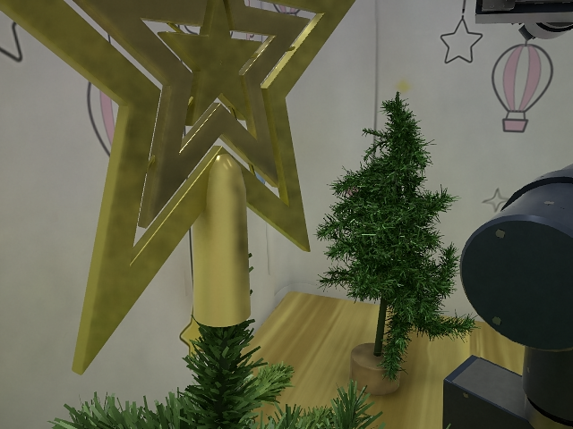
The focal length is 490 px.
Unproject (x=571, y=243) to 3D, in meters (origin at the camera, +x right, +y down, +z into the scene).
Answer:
(0.115, 0.012, 0.199)

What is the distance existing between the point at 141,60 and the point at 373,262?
588 mm

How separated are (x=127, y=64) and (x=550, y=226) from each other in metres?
0.179

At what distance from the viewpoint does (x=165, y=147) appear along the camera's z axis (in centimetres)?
10.9

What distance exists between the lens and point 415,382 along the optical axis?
0.742 m

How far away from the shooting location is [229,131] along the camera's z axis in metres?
0.127

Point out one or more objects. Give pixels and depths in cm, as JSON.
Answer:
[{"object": "gold star ornament", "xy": [265, 104], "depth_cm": 14.0}]

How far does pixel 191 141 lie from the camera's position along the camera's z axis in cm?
11.6

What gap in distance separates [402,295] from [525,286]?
1.534 feet

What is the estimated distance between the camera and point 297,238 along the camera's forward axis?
0.164 meters

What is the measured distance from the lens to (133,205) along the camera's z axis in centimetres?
10.4

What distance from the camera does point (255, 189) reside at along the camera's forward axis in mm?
140

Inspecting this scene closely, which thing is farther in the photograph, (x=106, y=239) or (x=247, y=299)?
(x=247, y=299)

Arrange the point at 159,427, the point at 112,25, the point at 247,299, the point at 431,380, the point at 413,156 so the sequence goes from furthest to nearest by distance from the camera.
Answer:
the point at 431,380 → the point at 413,156 → the point at 159,427 → the point at 247,299 → the point at 112,25

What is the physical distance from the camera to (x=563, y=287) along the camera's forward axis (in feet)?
0.680

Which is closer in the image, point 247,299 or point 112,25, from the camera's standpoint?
point 112,25

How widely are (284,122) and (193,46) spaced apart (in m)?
0.042

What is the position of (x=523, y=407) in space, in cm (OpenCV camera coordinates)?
(16.5, 13.4, 34.4)
